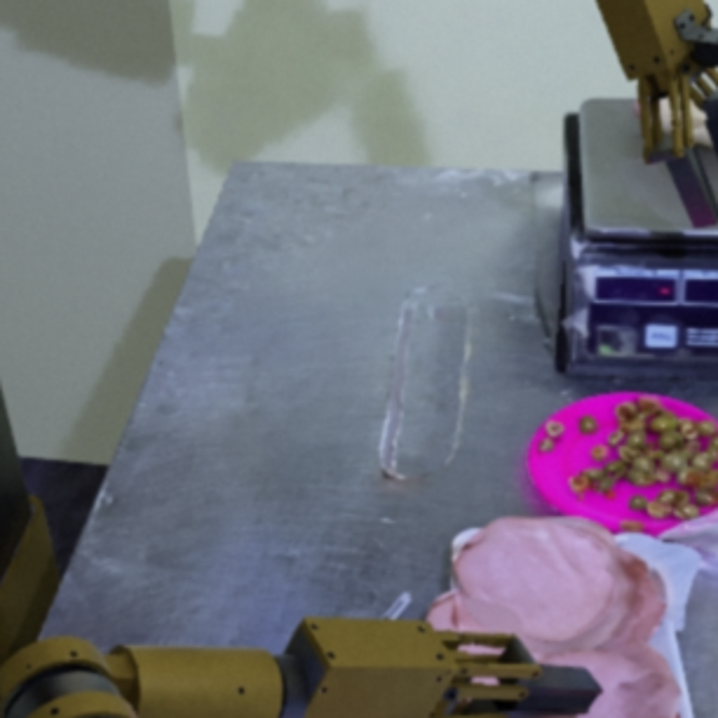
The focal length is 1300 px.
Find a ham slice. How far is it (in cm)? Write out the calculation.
Position in the image: (543, 587)
Edges: (483, 537), (602, 617)
Size in the image = √((602 - 483)² + (617 - 537)²) = 143 px
Actual size ≈ 11.2 cm
Distance = focal length · actual size / size in the image = 1300 · 11.2 / 143 = 101.8 cm
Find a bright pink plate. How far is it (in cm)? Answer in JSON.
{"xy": [566, 454], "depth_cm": 114.0}
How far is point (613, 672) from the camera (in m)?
0.92
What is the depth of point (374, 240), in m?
1.42
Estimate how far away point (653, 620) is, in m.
0.96
